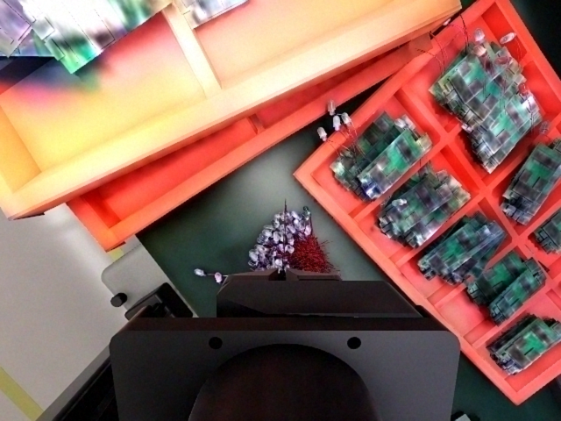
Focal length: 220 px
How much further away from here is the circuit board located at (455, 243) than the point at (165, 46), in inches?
By about 3.0 inches.

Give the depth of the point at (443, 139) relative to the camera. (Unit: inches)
Approximately 9.5 inches.

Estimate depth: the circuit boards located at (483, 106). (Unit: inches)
Looks like 9.2 inches.

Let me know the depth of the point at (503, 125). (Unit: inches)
9.6 inches, roughly.

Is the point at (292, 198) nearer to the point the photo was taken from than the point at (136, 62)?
no

